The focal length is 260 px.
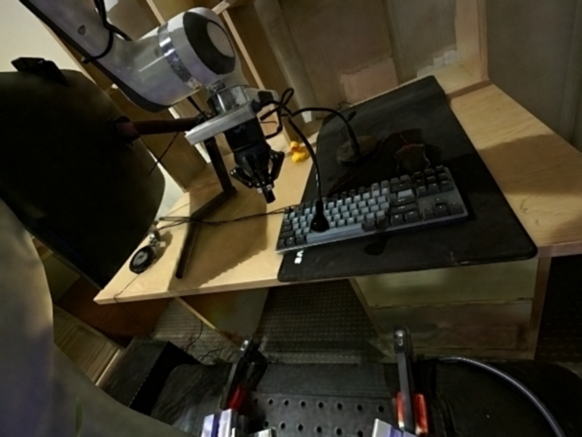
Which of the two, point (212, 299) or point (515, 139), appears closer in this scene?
point (515, 139)

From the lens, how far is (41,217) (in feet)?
1.54

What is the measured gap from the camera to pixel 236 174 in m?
0.55

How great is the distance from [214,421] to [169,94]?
18.85 inches

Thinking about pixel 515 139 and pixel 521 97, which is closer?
pixel 515 139

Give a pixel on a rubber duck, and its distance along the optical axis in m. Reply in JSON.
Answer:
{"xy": [299, 151], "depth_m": 0.889}

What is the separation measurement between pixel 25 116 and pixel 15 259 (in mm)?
661

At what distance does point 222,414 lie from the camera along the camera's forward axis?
0.34m

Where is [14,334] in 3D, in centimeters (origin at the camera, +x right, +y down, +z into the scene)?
(-4.3, 1.8, 4.0)

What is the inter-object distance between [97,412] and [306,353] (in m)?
1.24

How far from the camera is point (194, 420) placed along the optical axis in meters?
0.41

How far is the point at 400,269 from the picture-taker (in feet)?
1.33

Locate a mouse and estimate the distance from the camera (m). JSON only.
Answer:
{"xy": [410, 159], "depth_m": 0.557}

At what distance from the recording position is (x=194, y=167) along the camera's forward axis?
131.0cm

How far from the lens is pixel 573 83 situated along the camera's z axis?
899 mm

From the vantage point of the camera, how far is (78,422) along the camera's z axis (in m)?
0.08

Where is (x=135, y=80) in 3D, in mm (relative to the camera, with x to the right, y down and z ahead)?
(-235, -208, 390)

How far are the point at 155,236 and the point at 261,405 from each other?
0.73 m

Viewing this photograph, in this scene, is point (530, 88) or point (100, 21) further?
point (530, 88)
